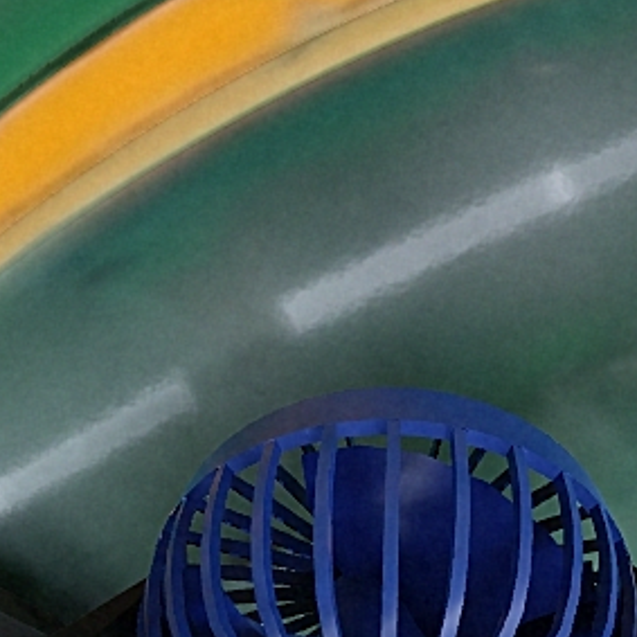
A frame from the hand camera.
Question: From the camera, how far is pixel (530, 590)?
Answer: 7.6 cm

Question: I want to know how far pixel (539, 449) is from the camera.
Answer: 8.5 cm

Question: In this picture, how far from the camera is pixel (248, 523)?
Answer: 10.8 cm

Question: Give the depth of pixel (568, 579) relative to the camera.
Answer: 6.7 cm

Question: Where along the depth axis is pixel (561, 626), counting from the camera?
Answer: 6.2 cm

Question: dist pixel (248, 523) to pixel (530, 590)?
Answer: 5.2 cm

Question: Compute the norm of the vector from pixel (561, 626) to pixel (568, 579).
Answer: 0.6 cm

